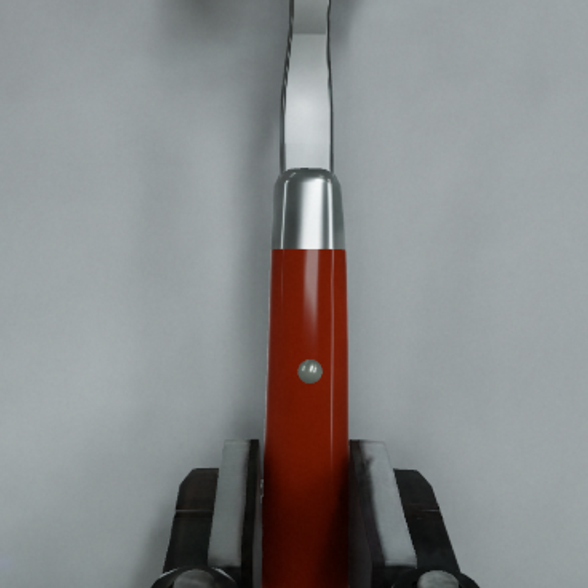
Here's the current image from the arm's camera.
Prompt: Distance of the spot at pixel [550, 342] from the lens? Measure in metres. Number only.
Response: 0.172

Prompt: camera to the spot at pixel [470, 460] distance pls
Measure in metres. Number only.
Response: 0.170

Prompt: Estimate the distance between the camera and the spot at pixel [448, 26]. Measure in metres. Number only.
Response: 0.178

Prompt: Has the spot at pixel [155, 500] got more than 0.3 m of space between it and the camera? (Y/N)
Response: N.

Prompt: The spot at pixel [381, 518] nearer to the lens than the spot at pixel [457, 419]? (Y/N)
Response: Y.

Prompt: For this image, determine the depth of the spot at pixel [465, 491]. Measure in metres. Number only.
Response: 0.169

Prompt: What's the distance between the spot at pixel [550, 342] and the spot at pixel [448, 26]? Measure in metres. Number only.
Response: 0.071

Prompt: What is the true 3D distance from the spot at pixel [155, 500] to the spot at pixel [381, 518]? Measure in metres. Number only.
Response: 0.067

